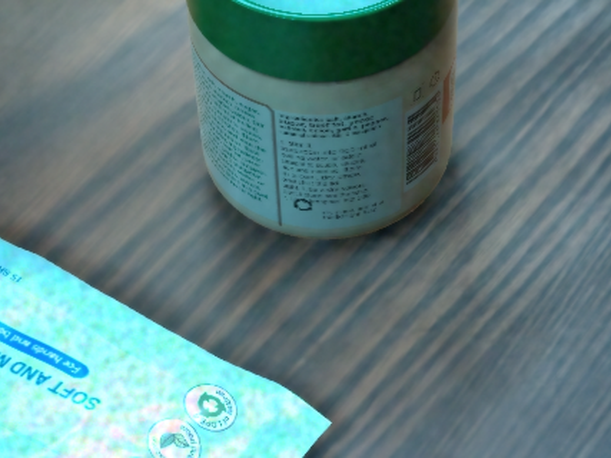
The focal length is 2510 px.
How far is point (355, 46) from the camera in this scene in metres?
0.586

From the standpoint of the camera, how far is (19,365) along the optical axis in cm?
59.3

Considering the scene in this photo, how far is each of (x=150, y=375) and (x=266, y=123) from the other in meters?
0.068

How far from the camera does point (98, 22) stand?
0.699 m

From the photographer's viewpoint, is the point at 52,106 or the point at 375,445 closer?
the point at 375,445

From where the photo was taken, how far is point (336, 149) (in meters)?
0.614

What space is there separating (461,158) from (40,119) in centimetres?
11.4

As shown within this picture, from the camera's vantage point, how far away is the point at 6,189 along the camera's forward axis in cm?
66.1

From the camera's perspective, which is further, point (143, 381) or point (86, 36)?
point (86, 36)

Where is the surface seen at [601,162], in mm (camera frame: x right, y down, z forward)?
(78, -18, 662)

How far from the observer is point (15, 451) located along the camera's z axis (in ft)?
1.883

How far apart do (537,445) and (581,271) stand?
0.181 feet

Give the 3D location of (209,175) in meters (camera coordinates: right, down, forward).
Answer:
(-0.025, -0.014, 0.663)

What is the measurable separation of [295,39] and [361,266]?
0.265ft

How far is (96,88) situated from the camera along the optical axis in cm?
68.3

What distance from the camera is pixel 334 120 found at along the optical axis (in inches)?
23.83

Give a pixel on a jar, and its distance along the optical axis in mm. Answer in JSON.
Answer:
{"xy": [387, 116], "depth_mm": 609}

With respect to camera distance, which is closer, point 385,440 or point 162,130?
point 385,440
